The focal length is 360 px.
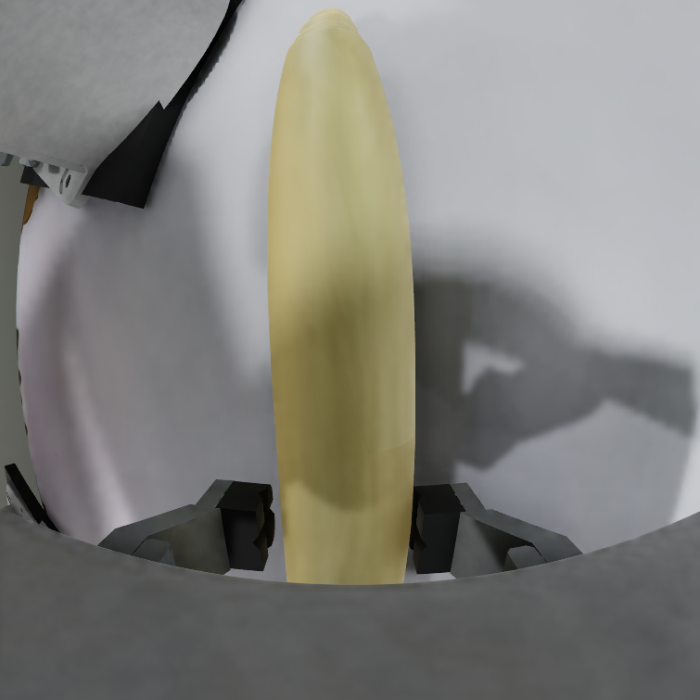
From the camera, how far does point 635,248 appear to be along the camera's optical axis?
7.8cm

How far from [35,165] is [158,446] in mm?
174

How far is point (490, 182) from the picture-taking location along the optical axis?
92mm

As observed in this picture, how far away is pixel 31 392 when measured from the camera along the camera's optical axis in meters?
0.214

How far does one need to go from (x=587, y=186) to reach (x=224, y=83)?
152 mm

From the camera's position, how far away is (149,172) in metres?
0.134

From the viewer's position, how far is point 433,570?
0.235 ft

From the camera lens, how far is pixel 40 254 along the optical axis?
0.194 metres

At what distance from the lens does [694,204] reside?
0.068 m

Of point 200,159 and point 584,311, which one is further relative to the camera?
point 200,159

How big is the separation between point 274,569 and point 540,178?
0.176 meters

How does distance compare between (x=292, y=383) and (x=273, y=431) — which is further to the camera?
(x=273, y=431)

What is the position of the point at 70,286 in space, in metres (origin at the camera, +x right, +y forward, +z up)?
(-0.174, 0.173, 0.040)

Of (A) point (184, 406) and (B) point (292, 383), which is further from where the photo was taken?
(A) point (184, 406)

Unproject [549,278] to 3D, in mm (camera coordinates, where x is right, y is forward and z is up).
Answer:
(57, 89, 20)

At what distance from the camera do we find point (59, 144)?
108mm

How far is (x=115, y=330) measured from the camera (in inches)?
6.12

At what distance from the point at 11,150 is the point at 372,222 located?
17.5 cm

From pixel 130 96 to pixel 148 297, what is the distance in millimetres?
94

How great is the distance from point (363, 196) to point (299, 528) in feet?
0.238

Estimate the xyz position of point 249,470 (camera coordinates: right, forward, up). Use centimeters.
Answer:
(-3.9, 13.0, -4.7)

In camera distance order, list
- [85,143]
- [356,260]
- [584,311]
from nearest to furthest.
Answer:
[356,260] → [584,311] → [85,143]

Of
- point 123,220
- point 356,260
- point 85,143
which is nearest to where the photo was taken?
point 356,260
